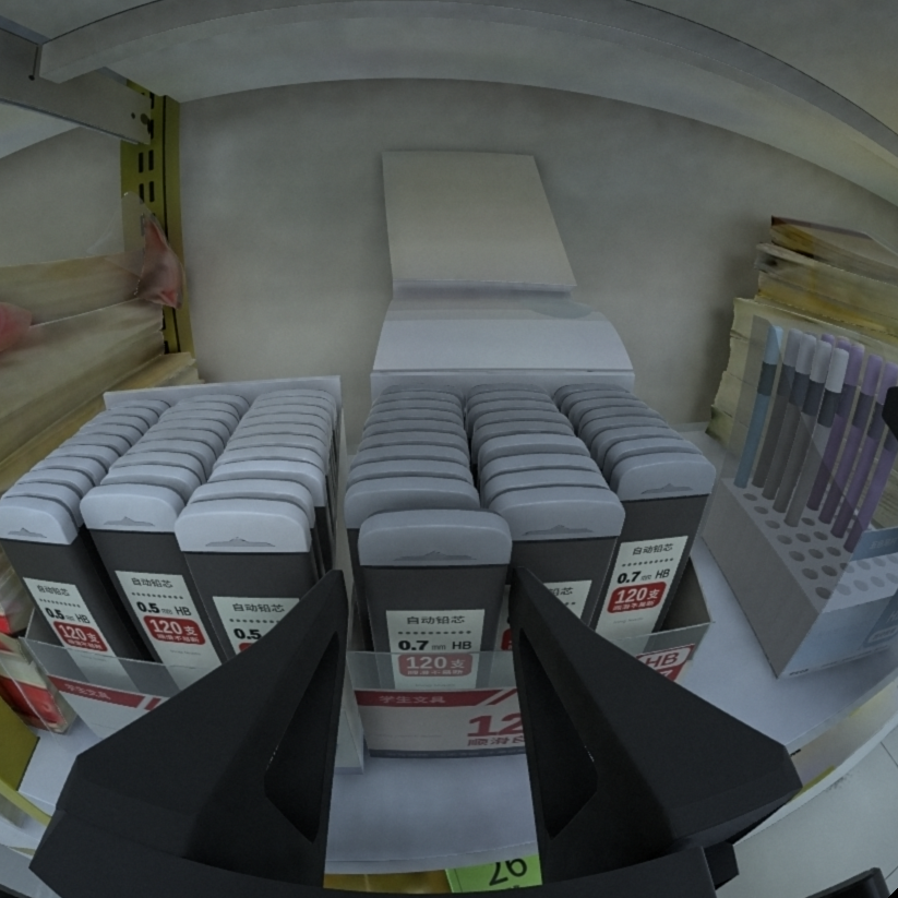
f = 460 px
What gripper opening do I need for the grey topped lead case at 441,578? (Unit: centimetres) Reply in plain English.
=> 3.2 centimetres wide.
